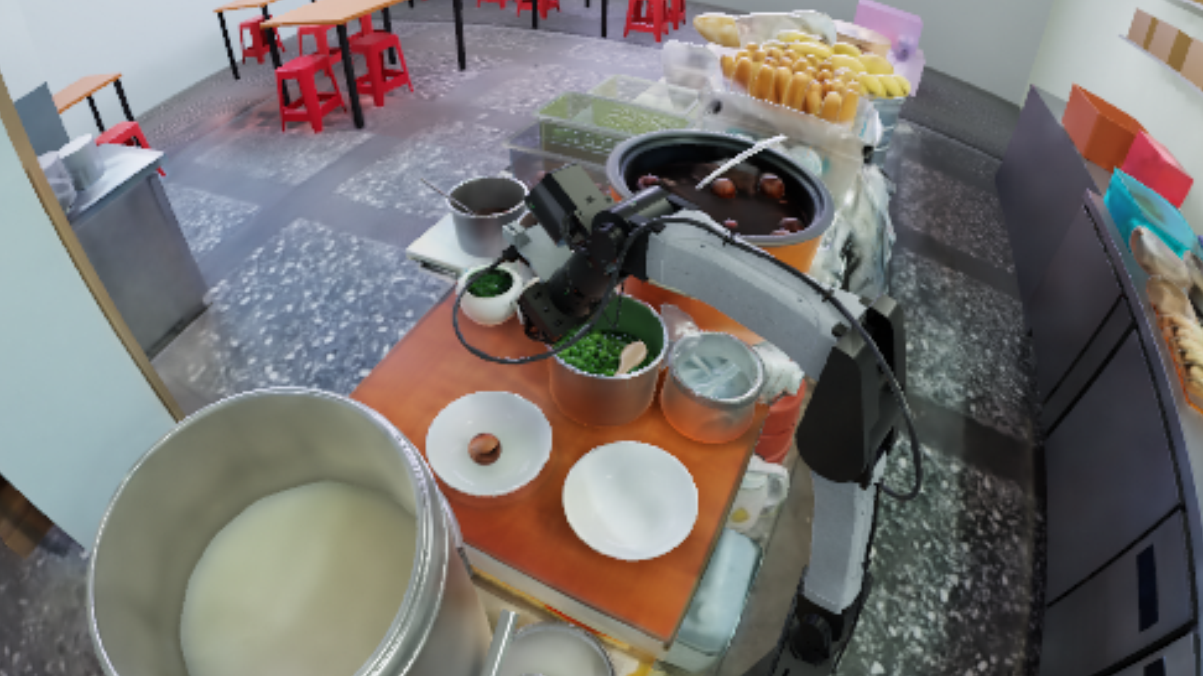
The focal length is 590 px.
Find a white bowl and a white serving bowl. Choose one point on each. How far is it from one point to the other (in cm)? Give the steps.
White bowl: pixel (634, 494), depth ~ 79.5 cm
White serving bowl: pixel (506, 419), depth ~ 86.1 cm
Difference across the image ~ 20.5 cm
Depth difference = 86.1 - 79.5 = 6.6 cm
Distance = sqrt(difference across the image**2 + depth difference**2) = sqrt(20.5**2 + 6.6**2) = 21.5 cm
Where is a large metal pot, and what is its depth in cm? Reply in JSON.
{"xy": [214, 610], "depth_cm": 60.9}
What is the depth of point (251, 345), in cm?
207.2
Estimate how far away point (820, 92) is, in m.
1.06
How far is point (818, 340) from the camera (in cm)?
39.5
